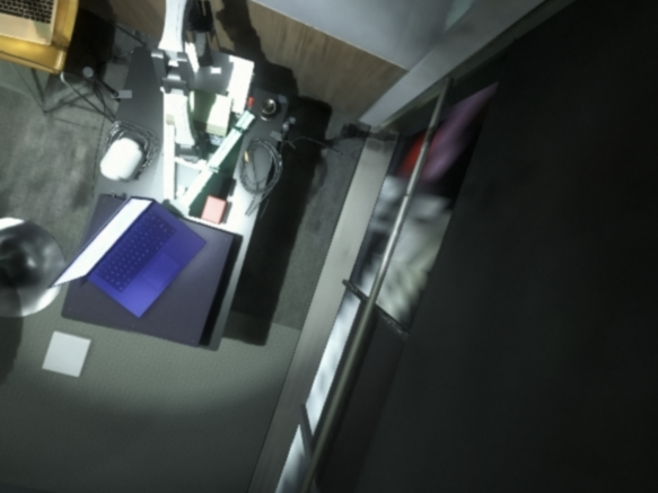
**Which is more close to camera, the white square near (82, 344) or the laptop near (31, 6)? Tell me briefly.**
The laptop, I think.

**The white square near (82, 344) is how far from the laptop near (31, 6), in centimeters? Tell me briefly.**
It comes to 182 centimeters.

**Could you estimate how far the white case near (124, 168) is from the camera, in centimeters? Tell me briefly.**
That's 122 centimeters.

**How far away from the viewer does pixel (49, 77) sit, in centimeters? Tell me briefly.**
It's roughly 205 centimeters from the lens.

**Please give distance of pixel (82, 223) from the yellow chair near (54, 61). (in centimeters) Tell me briefly.**
106 centimeters

**The yellow chair near (54, 61) — depth, in centimeters? Tell me briefly.**
Its depth is about 141 centimeters.

**Which is more close to camera, pixel (82, 223) or pixel (176, 100)? Tell me briefly.**
Pixel (176, 100) is closest.

**depth of pixel (158, 278)
(in centimeters) Tell me briefly.**
Its depth is about 125 centimeters.

